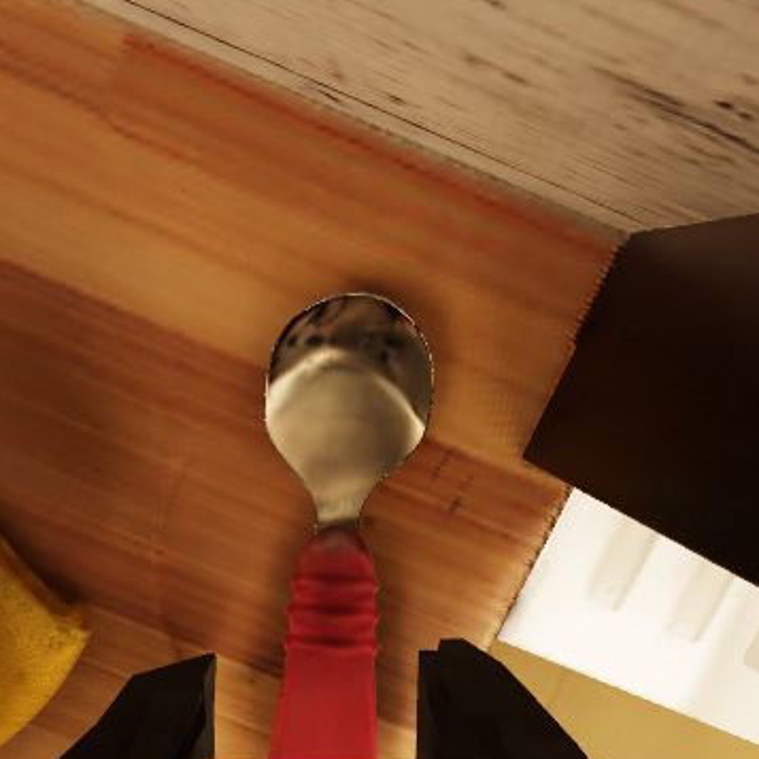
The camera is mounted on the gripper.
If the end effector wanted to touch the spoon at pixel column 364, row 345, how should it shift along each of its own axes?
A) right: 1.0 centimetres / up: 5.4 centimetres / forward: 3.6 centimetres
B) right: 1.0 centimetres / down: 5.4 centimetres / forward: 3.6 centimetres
A)
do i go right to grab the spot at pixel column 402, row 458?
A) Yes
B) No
A)
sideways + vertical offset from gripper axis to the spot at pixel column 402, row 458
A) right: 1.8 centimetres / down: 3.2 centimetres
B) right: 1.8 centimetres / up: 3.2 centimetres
B)
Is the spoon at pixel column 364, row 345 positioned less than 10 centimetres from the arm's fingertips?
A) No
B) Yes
B)
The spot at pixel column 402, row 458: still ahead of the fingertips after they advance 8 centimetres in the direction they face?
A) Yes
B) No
B)
